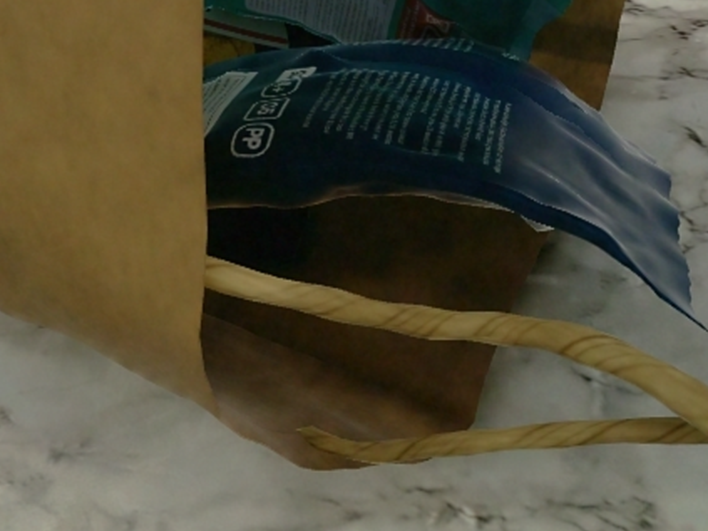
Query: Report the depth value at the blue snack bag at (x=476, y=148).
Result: 163 mm
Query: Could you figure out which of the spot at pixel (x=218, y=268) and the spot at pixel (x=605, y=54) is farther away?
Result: the spot at pixel (x=605, y=54)
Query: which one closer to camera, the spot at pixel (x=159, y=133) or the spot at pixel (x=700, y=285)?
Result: the spot at pixel (x=159, y=133)
